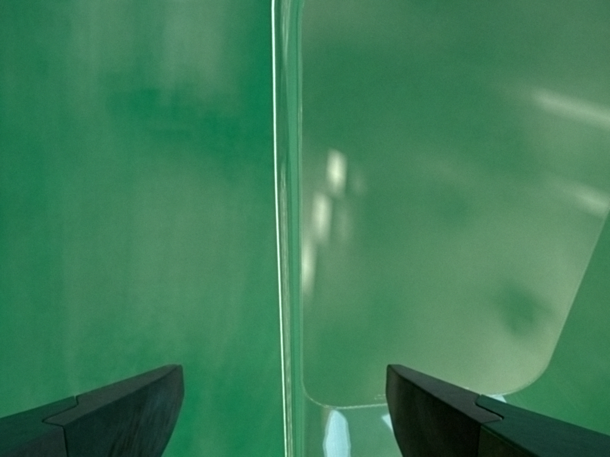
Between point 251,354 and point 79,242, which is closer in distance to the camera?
point 79,242

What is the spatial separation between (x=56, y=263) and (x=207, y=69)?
0.360 feet

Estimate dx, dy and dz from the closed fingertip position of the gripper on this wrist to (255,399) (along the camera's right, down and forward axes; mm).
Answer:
(-23, 56, 117)

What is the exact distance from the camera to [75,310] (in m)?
0.195

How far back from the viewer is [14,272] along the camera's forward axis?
182 millimetres

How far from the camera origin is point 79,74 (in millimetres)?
147

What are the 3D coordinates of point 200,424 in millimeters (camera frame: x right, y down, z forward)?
(-62, 116, 243)

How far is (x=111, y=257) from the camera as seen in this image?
0.183 m

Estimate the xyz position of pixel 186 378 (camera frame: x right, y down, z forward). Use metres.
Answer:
(-0.065, 0.082, 0.223)

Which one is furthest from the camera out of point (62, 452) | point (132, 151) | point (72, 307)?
point (72, 307)

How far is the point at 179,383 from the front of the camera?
11.5 cm

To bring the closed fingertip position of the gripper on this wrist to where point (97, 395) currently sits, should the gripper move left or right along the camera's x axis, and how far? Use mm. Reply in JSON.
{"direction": "left", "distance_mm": 37}

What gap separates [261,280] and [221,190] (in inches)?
1.95

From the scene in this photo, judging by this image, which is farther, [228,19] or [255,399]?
[255,399]

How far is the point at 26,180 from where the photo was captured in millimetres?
163

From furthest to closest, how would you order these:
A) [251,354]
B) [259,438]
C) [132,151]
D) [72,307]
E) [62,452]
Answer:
[259,438], [251,354], [72,307], [132,151], [62,452]

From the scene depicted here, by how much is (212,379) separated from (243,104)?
0.150 metres

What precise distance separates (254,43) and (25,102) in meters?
0.086

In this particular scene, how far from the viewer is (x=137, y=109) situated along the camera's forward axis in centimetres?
15.4

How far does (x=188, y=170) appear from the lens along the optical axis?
0.168 m

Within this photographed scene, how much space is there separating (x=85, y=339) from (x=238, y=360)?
7.7 cm

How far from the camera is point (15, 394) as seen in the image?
8.55 inches

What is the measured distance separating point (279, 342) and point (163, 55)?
0.146 meters

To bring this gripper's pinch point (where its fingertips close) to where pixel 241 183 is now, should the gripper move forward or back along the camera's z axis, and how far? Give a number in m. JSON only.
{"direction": "forward", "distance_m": 0.053}

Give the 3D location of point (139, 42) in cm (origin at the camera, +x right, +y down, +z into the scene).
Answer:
(-5.8, -6.5, 14.4)

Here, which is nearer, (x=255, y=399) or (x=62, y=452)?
(x=62, y=452)

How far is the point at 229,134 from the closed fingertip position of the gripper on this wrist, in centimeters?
9.3
